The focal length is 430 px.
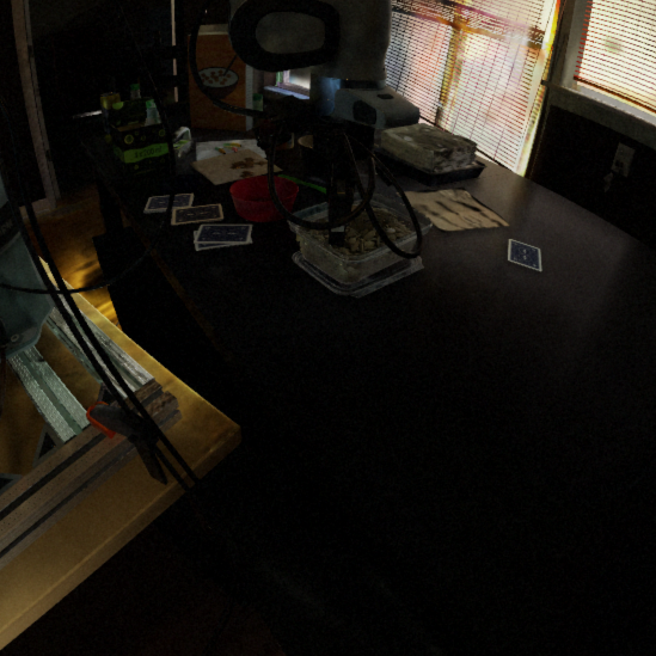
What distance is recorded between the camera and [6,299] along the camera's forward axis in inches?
14.15

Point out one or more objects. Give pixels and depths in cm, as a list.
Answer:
- black tray (429, 177): 86.3 cm

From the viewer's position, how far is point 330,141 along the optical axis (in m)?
0.460

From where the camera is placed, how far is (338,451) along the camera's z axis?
1.255ft

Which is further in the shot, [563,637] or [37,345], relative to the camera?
[37,345]

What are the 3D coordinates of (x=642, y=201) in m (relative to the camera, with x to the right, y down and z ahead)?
(1.110, -0.445, 1.180)

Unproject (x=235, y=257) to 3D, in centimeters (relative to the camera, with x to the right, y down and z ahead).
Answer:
(-13.5, -10.4, 61.3)

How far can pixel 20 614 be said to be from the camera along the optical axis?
232 millimetres

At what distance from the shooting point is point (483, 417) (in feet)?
1.383

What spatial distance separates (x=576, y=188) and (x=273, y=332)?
4.717ft

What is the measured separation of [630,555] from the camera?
0.297m

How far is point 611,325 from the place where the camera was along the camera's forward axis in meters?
0.563

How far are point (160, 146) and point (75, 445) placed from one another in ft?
2.375

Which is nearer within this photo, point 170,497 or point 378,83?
point 170,497

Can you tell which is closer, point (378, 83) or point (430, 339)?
point (378, 83)

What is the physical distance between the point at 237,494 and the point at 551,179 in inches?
60.84

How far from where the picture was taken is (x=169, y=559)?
0.921 metres

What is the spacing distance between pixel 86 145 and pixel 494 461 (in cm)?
129.8
